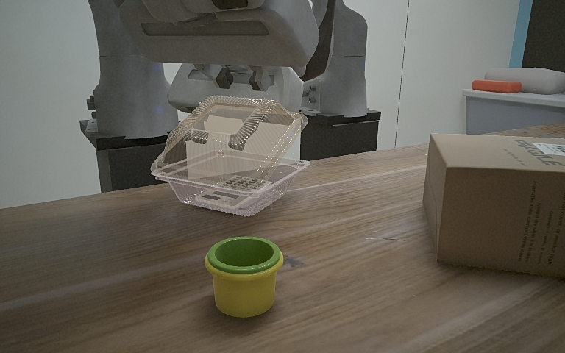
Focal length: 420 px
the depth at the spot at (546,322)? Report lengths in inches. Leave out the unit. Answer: 11.4
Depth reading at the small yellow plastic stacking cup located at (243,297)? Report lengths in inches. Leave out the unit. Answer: 11.1
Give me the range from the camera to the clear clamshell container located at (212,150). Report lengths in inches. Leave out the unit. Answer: 16.9
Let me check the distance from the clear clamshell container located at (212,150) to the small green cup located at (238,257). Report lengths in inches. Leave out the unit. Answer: 5.8
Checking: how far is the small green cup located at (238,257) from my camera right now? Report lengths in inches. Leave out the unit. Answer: 12.5
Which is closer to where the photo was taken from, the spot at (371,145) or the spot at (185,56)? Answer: spot at (185,56)
